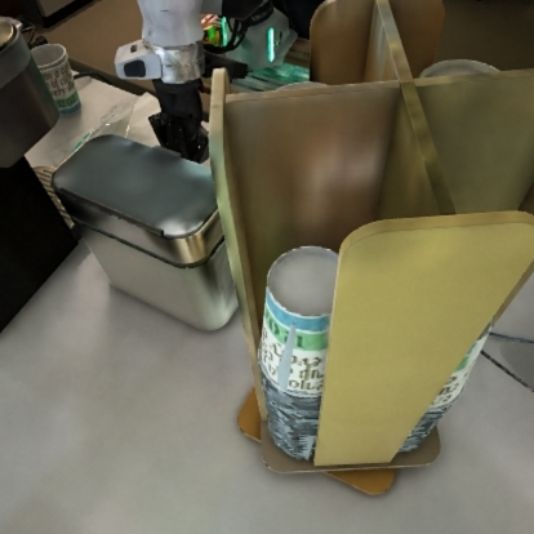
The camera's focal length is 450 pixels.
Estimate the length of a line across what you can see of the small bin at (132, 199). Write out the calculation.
True size ≈ 32.0 cm
Edge pixels: (104, 135), (222, 326)
Apparent size = √((222 − 104)² + (326 − 135)²) = 225 px
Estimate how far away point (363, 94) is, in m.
0.255
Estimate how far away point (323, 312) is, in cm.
30.7
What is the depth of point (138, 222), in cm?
54.2
